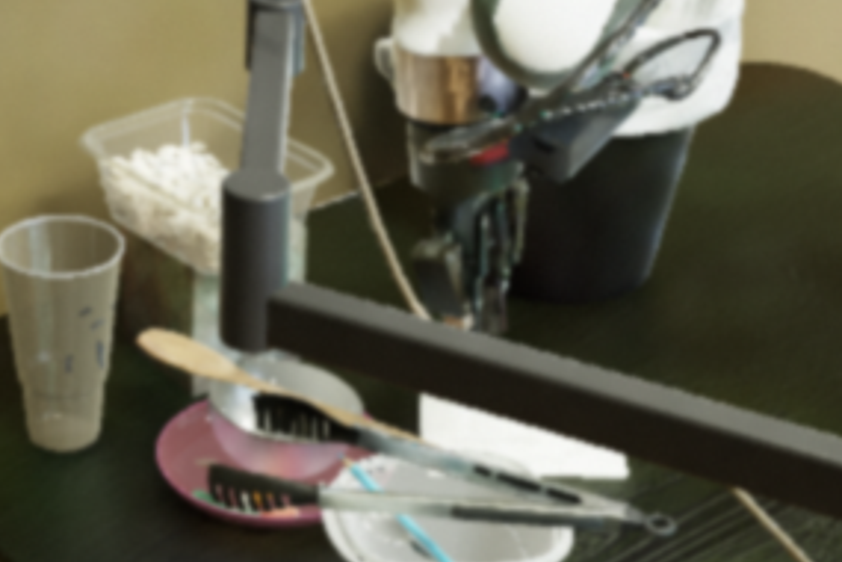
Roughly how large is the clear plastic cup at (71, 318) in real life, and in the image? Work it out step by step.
True size ≈ 17.9 cm
Edge pixels: (53, 216), (94, 437)
Apparent size = sqrt((94 - 53)^2 + (437 - 216)^2) = 225 px
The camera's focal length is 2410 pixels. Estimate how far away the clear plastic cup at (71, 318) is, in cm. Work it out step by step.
Distance from the camera = focal length * true size / apparent size = 2410 * 17.9 / 225 = 191.7 cm
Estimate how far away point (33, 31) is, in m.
2.01
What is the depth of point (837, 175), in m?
2.40
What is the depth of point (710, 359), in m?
2.08
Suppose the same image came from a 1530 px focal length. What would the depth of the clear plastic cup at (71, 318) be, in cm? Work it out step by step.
Distance from the camera = focal length * true size / apparent size = 1530 * 17.9 / 225 = 121.7 cm
